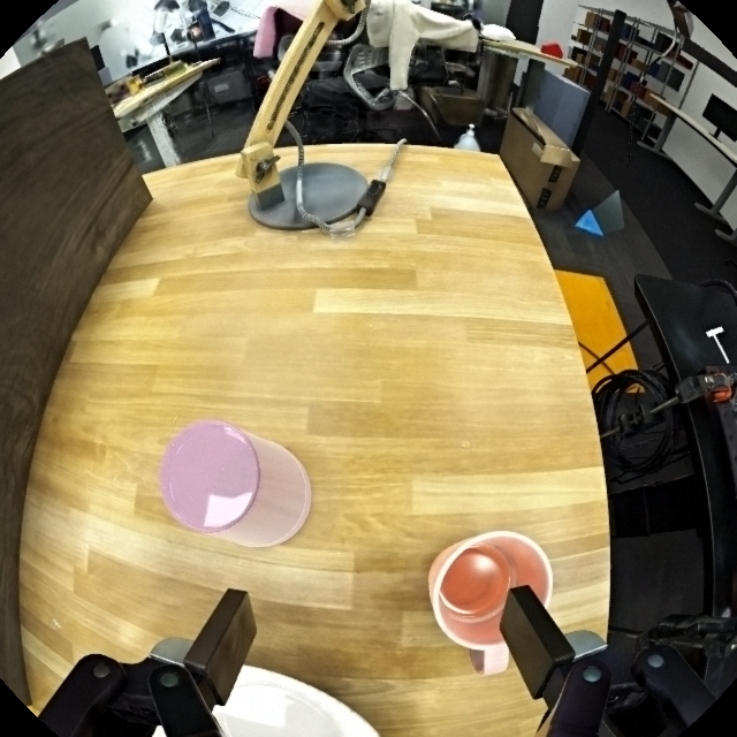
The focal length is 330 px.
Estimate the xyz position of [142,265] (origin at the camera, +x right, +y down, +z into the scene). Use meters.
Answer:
(-0.272, -0.124, 0.321)

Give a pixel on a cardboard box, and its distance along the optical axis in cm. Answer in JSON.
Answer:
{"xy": [545, 189], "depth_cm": 130.9}

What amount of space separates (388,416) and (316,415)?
0.05m

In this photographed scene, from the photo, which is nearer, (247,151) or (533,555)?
(533,555)

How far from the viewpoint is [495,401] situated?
9.46 inches

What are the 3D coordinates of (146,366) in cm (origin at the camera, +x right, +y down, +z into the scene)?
(-20.4, -0.2, 25.8)

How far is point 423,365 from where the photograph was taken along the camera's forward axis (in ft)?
0.84

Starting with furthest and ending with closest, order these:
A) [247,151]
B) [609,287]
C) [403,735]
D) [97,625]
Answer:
1. [609,287]
2. [247,151]
3. [97,625]
4. [403,735]

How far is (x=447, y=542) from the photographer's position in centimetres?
19.5

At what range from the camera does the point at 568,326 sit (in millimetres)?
273

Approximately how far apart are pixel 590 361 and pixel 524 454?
1.12 metres

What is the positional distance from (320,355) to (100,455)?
0.22 metres

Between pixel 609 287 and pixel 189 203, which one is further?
pixel 609 287

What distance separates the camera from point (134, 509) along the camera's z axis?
0.655 ft

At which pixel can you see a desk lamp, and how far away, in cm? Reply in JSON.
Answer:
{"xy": [267, 197], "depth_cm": 32.3}

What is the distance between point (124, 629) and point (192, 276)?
33.9cm

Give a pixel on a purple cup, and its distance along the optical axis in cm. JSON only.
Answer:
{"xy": [204, 489], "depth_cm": 13.4}

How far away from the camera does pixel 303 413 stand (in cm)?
23.8

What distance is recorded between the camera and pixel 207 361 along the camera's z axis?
0.851ft

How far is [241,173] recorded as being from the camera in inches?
11.62
